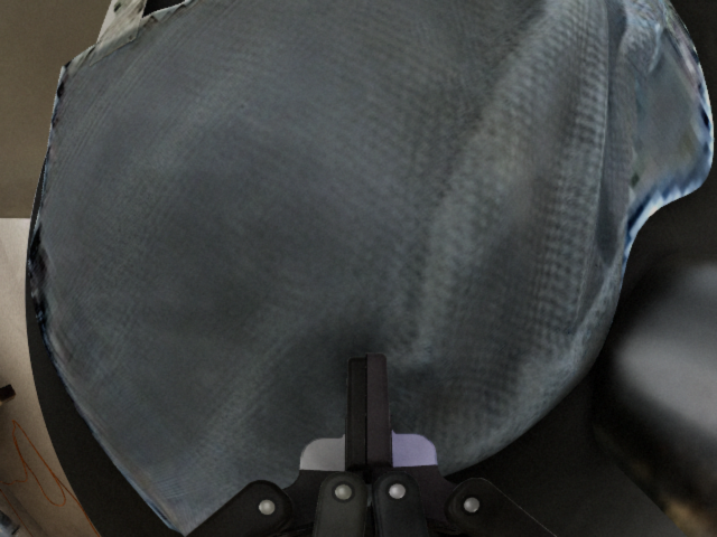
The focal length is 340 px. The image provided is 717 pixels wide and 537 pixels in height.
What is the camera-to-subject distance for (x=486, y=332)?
0.120 metres

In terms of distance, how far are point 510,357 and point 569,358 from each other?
1.03 inches

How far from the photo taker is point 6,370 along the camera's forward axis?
0.930 meters

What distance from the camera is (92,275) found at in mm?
123

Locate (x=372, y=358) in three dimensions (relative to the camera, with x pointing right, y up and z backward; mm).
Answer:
(4, -28, -102)

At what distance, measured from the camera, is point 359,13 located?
0.116m

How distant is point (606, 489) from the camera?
0.146 m

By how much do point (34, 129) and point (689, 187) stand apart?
0.798 meters

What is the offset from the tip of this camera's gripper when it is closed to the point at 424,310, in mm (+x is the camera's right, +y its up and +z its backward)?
(19, 20, -1)

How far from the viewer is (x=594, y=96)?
4.08 inches

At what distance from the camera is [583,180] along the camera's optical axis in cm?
11.0

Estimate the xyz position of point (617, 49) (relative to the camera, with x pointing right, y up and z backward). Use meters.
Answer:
(0.129, 0.109, -0.109)

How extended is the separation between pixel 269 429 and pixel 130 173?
124mm

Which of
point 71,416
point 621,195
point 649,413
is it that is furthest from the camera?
point 71,416

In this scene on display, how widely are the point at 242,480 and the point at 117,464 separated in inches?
3.22

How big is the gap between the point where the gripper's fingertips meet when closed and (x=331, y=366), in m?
0.018

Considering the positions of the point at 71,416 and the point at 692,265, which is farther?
the point at 71,416

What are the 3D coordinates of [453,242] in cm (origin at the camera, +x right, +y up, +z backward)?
(3.1, 0.9, -10.8)

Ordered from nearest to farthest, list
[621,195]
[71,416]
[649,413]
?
[649,413] < [621,195] < [71,416]

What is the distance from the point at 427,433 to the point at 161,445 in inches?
4.96

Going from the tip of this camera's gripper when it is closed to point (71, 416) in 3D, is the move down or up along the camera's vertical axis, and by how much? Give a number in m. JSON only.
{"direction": "down", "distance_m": 0.057}

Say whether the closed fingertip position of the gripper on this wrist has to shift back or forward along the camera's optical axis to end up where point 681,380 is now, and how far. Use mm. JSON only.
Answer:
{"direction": "back", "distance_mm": 31}

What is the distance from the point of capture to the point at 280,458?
0.128 metres

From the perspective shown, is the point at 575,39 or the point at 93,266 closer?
the point at 575,39

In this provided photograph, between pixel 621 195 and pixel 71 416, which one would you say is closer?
pixel 621 195

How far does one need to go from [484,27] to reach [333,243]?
0.110 m

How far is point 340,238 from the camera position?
0.120 m
